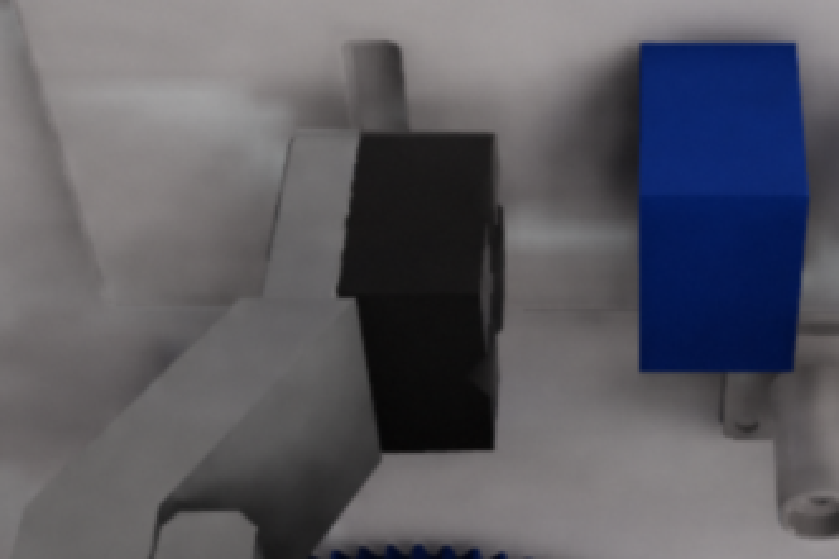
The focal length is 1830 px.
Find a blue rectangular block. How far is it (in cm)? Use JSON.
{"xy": [718, 276], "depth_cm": 13.7}
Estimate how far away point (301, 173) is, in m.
0.127
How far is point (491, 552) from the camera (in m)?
0.210
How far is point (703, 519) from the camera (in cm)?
20.5
